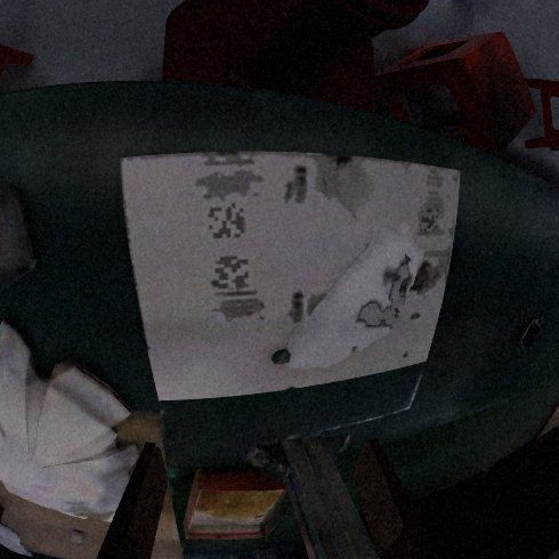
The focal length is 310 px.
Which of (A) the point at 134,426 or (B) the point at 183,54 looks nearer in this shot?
(A) the point at 134,426

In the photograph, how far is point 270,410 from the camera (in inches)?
10.66

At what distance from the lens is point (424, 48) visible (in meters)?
0.782

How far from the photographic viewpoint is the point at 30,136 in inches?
5.58

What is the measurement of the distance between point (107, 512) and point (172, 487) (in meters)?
0.096

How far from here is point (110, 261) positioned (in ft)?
0.618

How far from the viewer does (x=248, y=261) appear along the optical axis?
212mm

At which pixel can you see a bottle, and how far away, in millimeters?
[7,253], 136 millimeters

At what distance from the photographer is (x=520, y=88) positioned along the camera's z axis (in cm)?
57.7

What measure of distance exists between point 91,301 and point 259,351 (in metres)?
0.134

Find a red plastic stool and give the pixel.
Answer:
[495,75]

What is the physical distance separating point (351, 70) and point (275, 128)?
27.89 inches

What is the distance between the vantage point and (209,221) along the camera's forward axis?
195 millimetres

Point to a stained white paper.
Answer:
[249,280]

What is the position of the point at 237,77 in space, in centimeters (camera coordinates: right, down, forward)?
(-8.8, -48.1, 61.9)

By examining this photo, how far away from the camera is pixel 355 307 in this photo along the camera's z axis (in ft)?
0.793

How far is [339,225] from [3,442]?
0.356 metres

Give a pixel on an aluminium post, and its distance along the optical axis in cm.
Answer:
[334, 534], 19.1 cm

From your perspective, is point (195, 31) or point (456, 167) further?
point (195, 31)

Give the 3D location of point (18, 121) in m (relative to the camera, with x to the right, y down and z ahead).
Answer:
(-0.174, -0.107, 0.135)

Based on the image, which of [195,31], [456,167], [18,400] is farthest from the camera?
[195,31]
